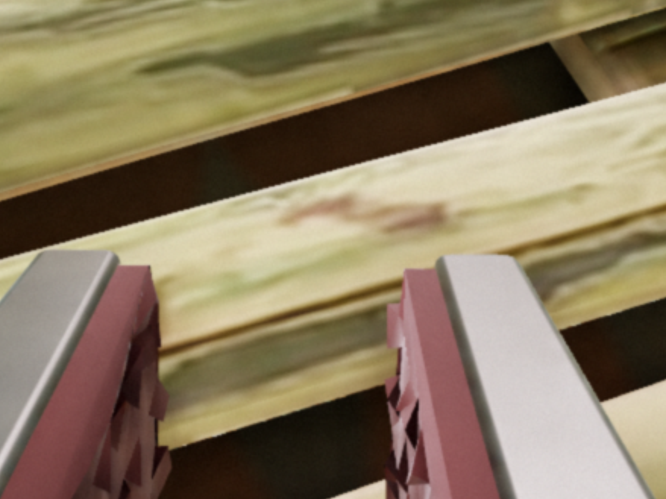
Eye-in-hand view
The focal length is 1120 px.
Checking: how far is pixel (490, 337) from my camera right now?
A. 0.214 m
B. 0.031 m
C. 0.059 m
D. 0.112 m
C
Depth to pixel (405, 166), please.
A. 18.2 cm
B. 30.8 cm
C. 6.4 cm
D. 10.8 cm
D
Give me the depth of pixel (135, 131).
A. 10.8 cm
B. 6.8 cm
A
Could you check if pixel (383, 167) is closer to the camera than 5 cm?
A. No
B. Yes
A
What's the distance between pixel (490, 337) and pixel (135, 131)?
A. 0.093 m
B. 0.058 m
B
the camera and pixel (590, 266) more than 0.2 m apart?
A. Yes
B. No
B
